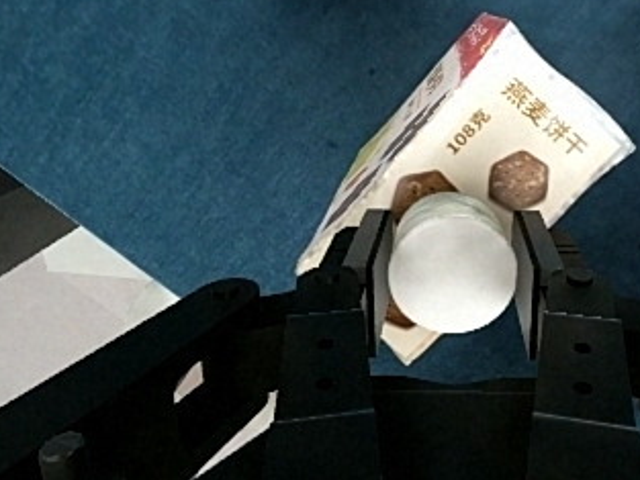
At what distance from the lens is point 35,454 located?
3.36 inches

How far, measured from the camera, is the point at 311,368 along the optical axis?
8.4 cm

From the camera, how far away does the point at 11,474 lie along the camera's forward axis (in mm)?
83

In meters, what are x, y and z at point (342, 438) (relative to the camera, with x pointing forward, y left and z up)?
(0.068, -0.003, -0.021)

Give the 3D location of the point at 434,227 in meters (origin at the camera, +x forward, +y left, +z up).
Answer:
(0.142, -0.029, 0.003)

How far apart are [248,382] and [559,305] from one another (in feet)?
0.195

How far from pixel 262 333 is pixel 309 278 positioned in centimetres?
1.3

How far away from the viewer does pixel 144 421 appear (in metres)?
0.099

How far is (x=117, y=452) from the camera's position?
0.096 m

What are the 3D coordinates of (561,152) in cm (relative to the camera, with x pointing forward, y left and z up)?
(15.0, -6.7, 2.4)

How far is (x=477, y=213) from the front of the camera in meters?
0.145

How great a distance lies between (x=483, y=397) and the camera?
3.29 inches

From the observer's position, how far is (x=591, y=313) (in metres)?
0.097

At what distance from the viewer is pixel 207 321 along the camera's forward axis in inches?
4.28
